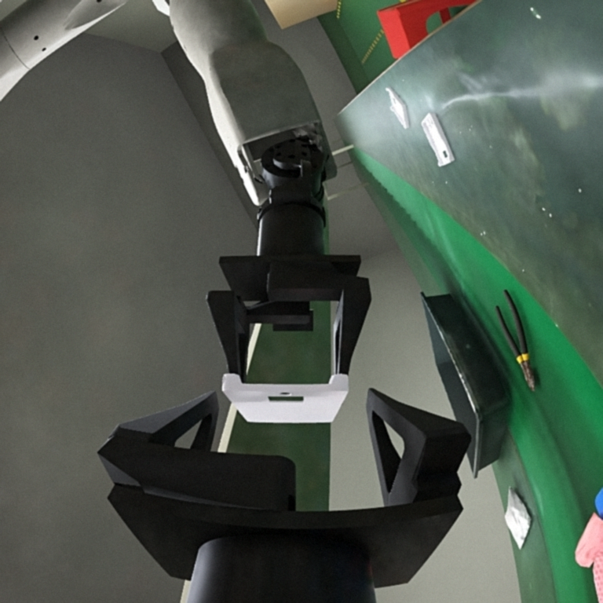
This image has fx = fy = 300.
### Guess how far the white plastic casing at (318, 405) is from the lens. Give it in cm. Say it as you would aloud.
Seventeen centimetres.

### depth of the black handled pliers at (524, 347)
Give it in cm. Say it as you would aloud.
Thirty-four centimetres.

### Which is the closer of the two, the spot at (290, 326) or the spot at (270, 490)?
The spot at (270, 490).

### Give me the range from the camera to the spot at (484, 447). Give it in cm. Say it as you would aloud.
Fifty-five centimetres.

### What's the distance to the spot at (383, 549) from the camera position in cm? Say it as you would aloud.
Seven centimetres.

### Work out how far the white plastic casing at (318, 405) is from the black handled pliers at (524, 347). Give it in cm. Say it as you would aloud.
Thirty-five centimetres.

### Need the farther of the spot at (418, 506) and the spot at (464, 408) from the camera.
The spot at (464, 408).

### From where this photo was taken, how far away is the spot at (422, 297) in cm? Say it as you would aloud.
Eighty-five centimetres.

